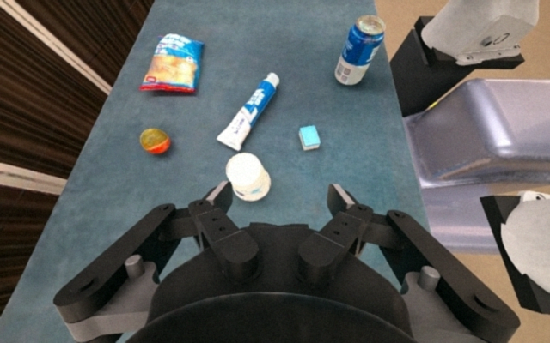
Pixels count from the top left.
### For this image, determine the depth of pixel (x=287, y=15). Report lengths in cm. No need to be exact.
About 50 cm

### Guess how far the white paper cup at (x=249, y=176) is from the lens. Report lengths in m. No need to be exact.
About 0.25 m

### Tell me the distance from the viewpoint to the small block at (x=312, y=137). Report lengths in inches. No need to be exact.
About 13 in

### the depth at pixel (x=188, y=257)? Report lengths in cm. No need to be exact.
About 28 cm

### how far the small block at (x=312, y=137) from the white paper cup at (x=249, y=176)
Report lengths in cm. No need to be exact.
About 16 cm

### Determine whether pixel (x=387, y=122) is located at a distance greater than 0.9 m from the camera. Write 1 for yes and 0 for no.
0

